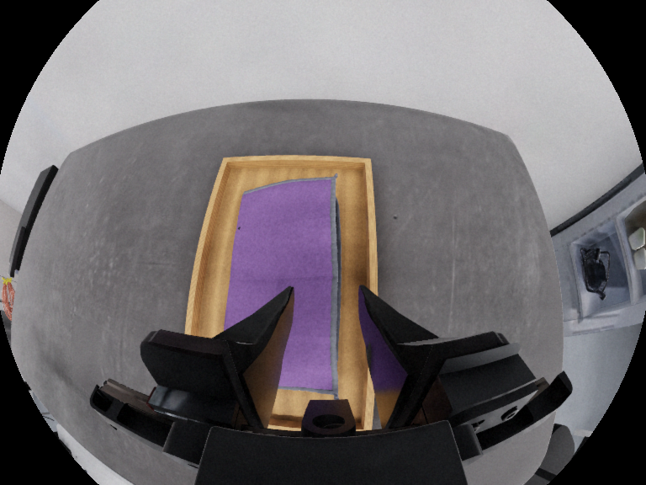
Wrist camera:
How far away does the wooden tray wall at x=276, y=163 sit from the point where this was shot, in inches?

Roughly 11.2 inches.

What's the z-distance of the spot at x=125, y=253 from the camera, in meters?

Roughly 0.256 meters.

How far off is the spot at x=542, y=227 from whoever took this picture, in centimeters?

27.5 centimeters or so.

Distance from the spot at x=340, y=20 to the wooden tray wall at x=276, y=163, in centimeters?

My estimate is 24.1 centimeters.

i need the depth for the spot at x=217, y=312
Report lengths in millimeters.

Estimated at 225 millimeters.

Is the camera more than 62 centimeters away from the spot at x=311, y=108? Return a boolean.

False

